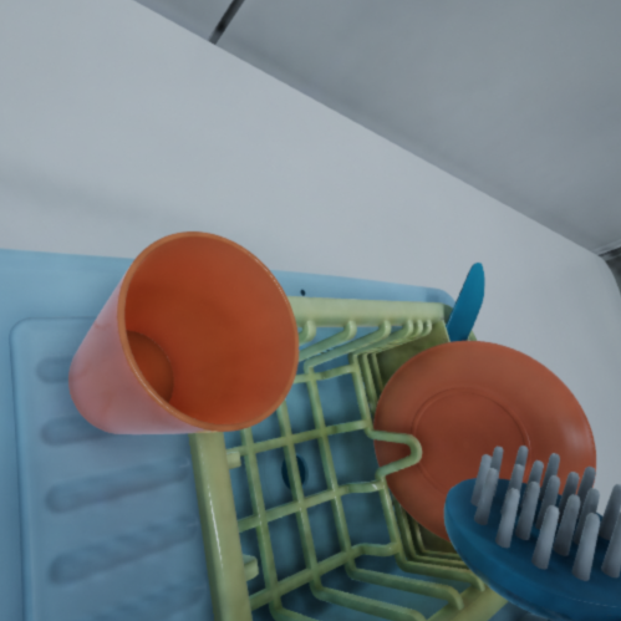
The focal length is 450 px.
- Tell me how far into the scene the blue brush near (x=592, y=570) sits, measured from the camera.
- The distance between the lens and the blue brush near (x=592, y=570) is 3.5 in.
- Exceeds 4.2 in in width: the orange cup near (x=148, y=355)? Reply YES or NO.
- NO
- Give the depth of the blue utensil near (x=468, y=315) relative to the camera.
- The distance between the lens and the blue utensil near (x=468, y=315) is 9.3 in.
- Where along the depth axis is the orange cup near (x=148, y=355), counting from the camera?
- The picture puts the orange cup near (x=148, y=355) at a depth of 5.2 in.
